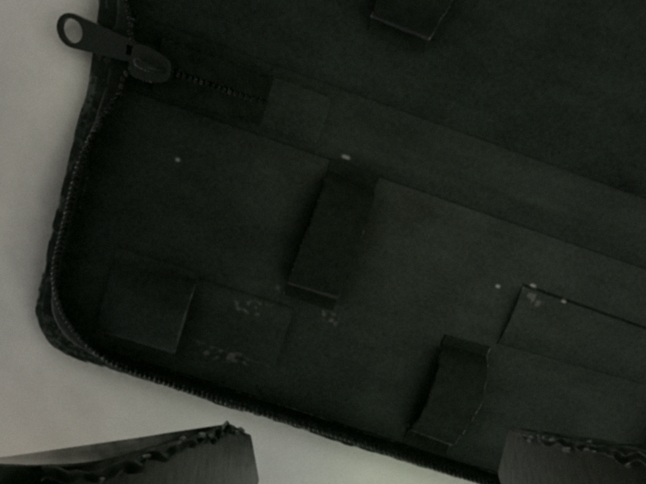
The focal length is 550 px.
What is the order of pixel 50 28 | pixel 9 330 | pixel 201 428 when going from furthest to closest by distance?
1. pixel 9 330
2. pixel 50 28
3. pixel 201 428

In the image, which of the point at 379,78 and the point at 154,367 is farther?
the point at 154,367

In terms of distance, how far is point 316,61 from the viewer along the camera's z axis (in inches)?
6.25

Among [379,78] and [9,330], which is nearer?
[379,78]

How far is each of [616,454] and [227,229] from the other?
0.445 ft

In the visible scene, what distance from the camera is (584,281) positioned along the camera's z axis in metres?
0.181

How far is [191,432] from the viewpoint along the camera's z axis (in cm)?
7.2

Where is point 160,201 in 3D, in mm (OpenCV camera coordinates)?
(-52, -13, 176)

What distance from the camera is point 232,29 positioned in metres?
0.157

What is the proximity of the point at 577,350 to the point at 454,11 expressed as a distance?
0.119 meters

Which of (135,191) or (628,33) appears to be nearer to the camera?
(628,33)

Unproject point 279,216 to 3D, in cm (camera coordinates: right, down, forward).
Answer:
(-1.4, -0.8, 17.7)

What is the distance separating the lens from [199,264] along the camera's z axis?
0.180 m

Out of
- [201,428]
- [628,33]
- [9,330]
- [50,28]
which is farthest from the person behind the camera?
[9,330]

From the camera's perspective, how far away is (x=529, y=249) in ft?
0.585

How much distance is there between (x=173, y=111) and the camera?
17.0 cm

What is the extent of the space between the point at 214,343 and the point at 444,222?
0.086 meters

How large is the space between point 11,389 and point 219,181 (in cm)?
10.5

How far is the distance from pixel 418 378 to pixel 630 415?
0.079 metres

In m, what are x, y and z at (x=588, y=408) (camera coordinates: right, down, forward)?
(0.095, 0.060, 0.191)

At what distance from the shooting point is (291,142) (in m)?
0.171

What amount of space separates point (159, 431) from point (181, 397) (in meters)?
0.016

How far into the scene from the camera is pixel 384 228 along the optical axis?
177mm
